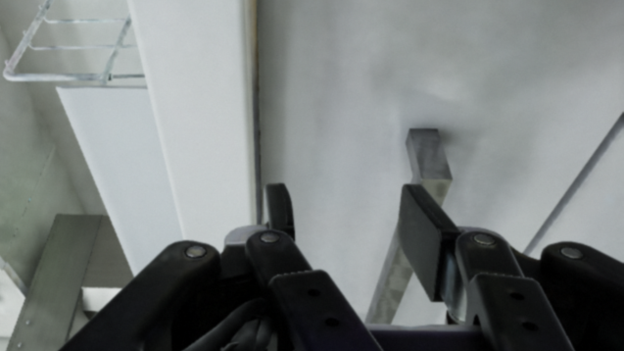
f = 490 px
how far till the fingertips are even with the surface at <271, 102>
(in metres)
I'd say 0.057 metres.
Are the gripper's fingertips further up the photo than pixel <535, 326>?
Yes.
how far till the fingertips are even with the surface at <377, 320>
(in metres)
I'd say 0.102 metres.
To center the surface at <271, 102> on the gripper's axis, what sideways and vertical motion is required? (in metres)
Go 0.022 metres to the left and 0.024 metres up.
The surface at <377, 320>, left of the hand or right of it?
Right.
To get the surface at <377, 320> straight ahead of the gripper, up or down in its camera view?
Go down.
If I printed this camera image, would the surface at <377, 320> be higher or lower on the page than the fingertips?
The surface at <377, 320> is lower in the camera image.
